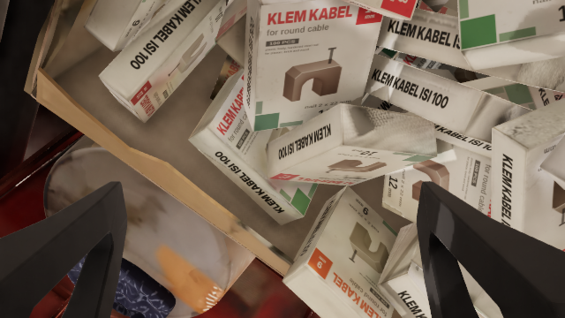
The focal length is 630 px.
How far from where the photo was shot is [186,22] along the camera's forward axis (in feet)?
1.266

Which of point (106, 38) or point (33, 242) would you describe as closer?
point (33, 242)

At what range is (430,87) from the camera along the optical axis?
333mm

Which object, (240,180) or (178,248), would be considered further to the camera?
(178,248)

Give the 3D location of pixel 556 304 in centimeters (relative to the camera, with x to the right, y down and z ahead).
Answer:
(4.1, 2.2, 9.4)

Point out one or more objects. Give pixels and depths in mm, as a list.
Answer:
- small white box [323,158]: 360 mm

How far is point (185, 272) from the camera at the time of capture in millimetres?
490

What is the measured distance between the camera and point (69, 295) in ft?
1.810

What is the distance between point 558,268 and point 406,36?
24.1cm

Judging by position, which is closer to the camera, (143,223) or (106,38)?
(106,38)

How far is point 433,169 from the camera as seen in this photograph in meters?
0.386

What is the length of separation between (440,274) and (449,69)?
33.9 centimetres

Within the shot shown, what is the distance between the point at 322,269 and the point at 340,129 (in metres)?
0.092

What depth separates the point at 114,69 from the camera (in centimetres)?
37.9

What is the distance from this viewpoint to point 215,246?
0.463 meters

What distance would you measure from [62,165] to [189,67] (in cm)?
12.9

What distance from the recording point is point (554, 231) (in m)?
0.329

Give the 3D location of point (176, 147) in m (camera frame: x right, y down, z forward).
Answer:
(-0.075, -0.008, 0.444)
